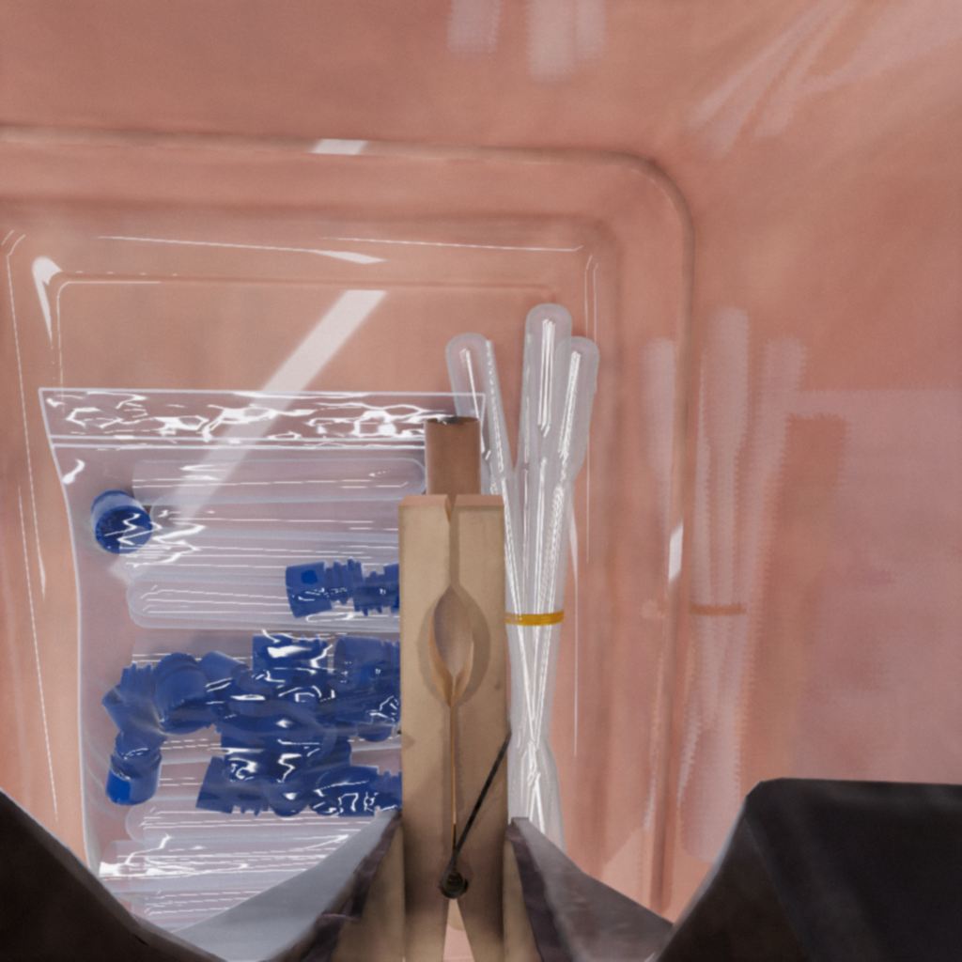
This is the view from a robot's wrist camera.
Q: Would point <543, 130> remain out ahead of the end effector after it moves 37 millimetres forward? Write 1 for yes and 0 for no.
A: 1
Q: Would the wooden clip at <443, 550> remain out ahead of the end effector after it moves 20 millimetres forward? Write 1 for yes and 0 for no.
A: 0
Q: Would point <753, 536> remain out ahead of the end effector after it moves 10 millimetres forward? Write 1 for yes and 0 for no.
A: 1
Q: Would point <613, 846> remain out ahead of the end effector after it moves 100 millimetres forward? Write 1 for yes and 0 for no.
A: 0
Q: gripper axis vs the wooden clip at <443, 550>: inside 20 millimetres? Write 1 for yes and 0 for no.
A: 0
Q: In image terms, is point <753, 536> left of the end effector? Write 1 for yes and 0 for no.
A: 0
Q: Please report the left/right offset of point <543, 130> from the gripper. Report lengths in millimetres. Count right as positive.
A: 17
